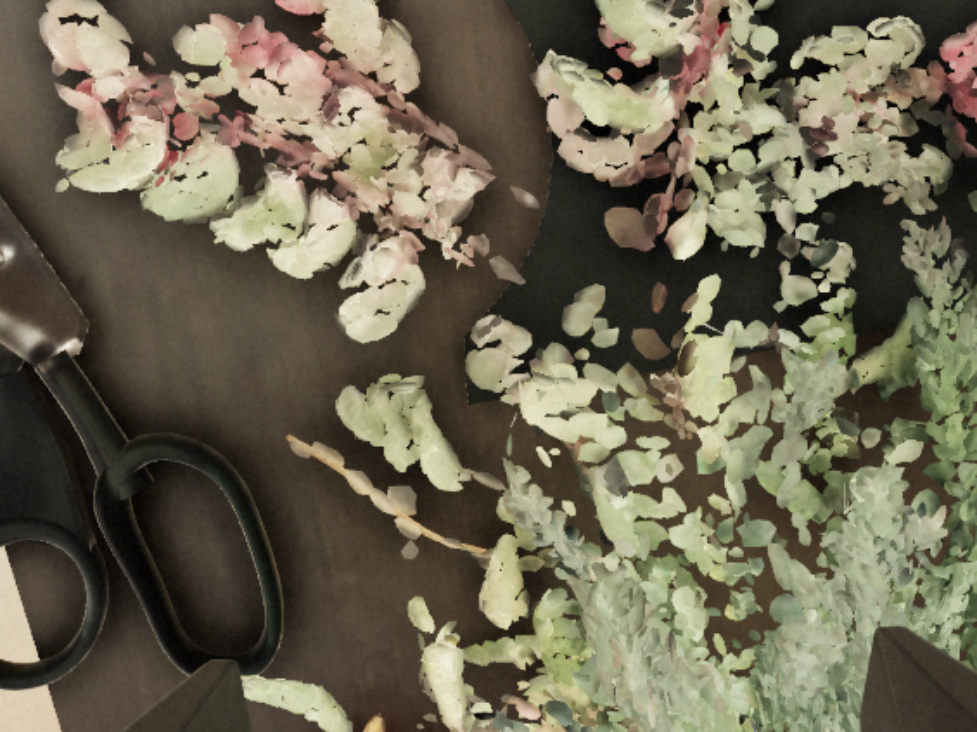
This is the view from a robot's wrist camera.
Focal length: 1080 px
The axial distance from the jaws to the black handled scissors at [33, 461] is 13 cm.
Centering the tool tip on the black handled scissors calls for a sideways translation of 11 cm left.
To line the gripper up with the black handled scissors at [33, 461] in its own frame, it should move 11 cm left and 5 cm down.
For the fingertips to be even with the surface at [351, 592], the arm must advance 13 cm.
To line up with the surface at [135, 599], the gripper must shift left.
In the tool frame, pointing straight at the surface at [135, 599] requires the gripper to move down.
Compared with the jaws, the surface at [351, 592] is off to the left.
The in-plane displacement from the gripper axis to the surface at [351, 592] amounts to 5 cm left and 9 cm down.
